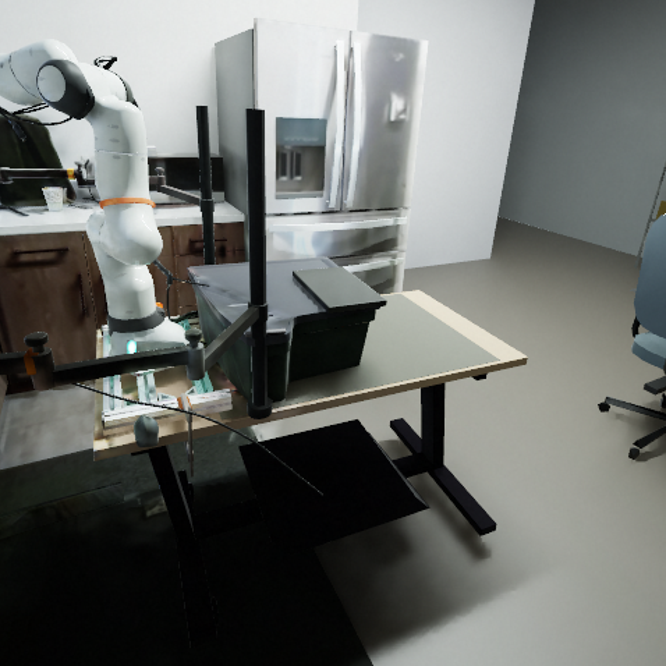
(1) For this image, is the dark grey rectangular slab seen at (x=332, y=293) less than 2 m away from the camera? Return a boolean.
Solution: true
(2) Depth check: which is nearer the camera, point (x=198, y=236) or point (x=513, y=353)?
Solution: point (x=513, y=353)
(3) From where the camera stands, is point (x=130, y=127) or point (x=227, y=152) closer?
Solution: point (x=130, y=127)
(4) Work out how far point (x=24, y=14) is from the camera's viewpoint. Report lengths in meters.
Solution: 2.19 m
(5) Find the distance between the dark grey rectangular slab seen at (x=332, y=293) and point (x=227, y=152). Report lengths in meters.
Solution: 1.79 m
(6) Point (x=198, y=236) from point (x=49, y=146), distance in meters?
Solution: 0.84 m
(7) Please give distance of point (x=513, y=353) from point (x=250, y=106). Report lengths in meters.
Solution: 1.66 m
